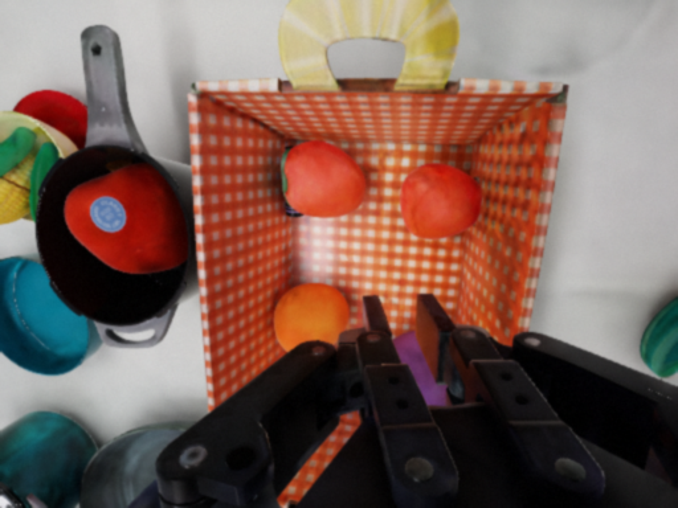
- the spot at (76,233) depth (from camera) (centimeters): 25
- the spot at (634,188) to the spot at (372,461) straight line (centimeters): 28
- camera depth of the spot at (495,422) (centimeters): 9
- the spot at (372,461) depth value (centimeters): 8
